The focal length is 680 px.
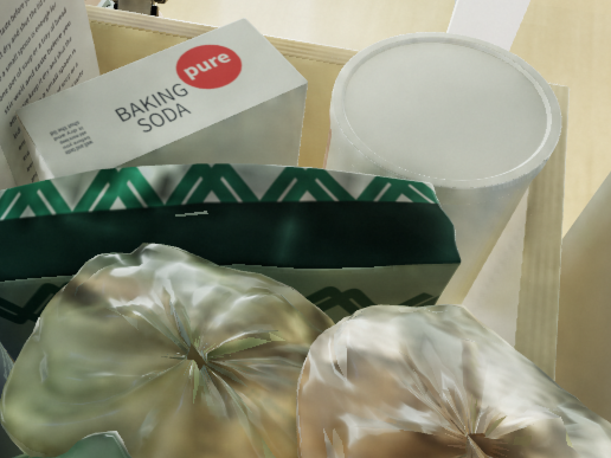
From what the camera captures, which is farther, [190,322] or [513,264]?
[513,264]

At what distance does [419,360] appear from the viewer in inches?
5.67

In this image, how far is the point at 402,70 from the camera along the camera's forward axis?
0.239 metres

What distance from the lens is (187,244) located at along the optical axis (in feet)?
0.591

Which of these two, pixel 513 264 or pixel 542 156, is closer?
pixel 542 156

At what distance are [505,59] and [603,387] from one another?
0.397ft

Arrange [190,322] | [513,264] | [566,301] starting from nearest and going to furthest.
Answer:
1. [190,322]
2. [513,264]
3. [566,301]

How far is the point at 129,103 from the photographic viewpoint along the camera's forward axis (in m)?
0.215

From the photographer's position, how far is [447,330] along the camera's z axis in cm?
15.9

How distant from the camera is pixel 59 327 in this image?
0.130 meters

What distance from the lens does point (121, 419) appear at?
0.114 metres

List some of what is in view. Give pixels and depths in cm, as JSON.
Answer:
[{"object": "translucent bag", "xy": [135, 367], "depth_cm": 12.5}]

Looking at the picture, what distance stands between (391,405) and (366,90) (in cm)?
13.1

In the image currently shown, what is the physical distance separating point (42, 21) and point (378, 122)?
4.50 inches

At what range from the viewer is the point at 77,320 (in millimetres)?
130

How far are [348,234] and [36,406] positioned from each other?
0.096m

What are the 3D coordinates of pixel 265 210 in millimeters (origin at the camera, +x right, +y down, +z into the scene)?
(-11, -5, 184)

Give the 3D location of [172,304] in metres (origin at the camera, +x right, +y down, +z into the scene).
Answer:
(-0.028, 0.016, 0.140)
